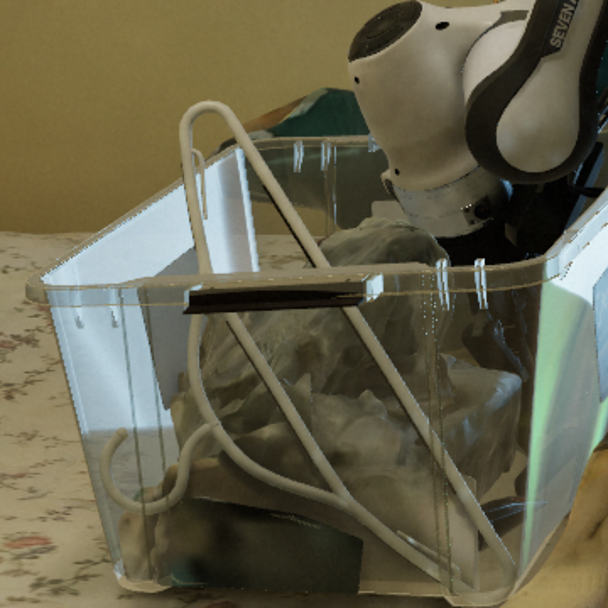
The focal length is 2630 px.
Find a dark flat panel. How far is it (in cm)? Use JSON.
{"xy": [203, 549], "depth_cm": 189.4}
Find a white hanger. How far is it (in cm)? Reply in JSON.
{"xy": [272, 188], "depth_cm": 193.2}
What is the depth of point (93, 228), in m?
3.315
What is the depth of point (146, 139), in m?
3.270
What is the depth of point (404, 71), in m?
2.038
